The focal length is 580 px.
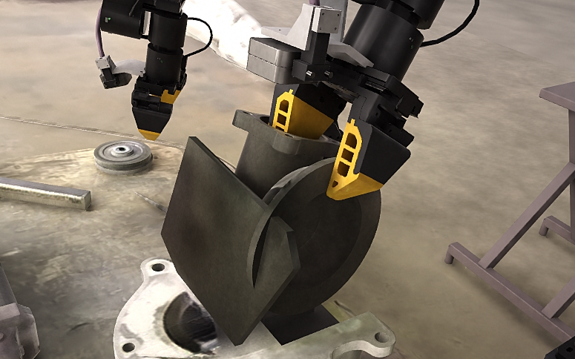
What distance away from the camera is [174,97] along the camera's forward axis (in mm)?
1047

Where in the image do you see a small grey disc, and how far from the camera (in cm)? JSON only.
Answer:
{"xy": [107, 155], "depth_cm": 102.9}

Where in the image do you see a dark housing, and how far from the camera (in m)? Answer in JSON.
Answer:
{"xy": [276, 185], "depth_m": 0.449}

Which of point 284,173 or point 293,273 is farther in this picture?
point 284,173

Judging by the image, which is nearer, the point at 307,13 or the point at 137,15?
the point at 307,13

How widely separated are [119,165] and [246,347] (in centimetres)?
59.6

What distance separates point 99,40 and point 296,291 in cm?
64.2

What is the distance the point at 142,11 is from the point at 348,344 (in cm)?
63.1

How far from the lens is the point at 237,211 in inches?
17.60

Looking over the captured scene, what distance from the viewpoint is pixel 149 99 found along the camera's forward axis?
92.4 cm

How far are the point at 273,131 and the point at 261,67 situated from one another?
0.240 ft

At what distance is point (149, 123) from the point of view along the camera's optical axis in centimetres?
93.7

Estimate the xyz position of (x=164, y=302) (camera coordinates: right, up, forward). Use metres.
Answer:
(-0.113, -0.114, 0.531)

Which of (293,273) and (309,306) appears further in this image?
(309,306)

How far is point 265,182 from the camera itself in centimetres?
47.7

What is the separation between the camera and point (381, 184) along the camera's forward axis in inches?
17.48

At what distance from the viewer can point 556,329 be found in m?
0.881

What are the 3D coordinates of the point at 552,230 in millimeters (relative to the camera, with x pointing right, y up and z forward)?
(544, -104, 1160)

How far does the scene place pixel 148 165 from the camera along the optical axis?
1035 mm
